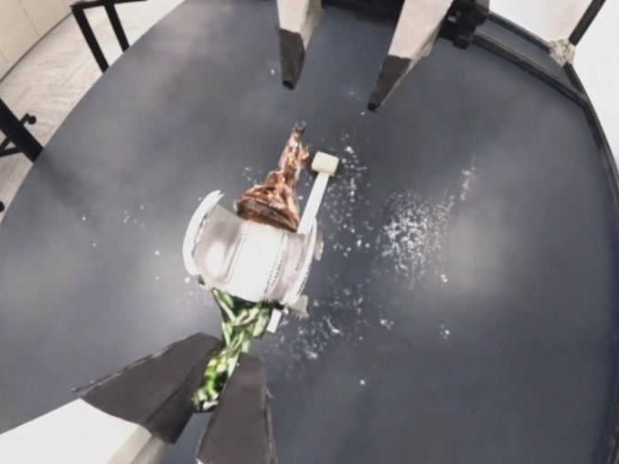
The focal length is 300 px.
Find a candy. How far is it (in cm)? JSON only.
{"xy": [275, 265], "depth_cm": 7.8}
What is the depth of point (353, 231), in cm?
23.1
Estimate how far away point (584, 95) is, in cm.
32.2
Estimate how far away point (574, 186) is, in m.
0.263
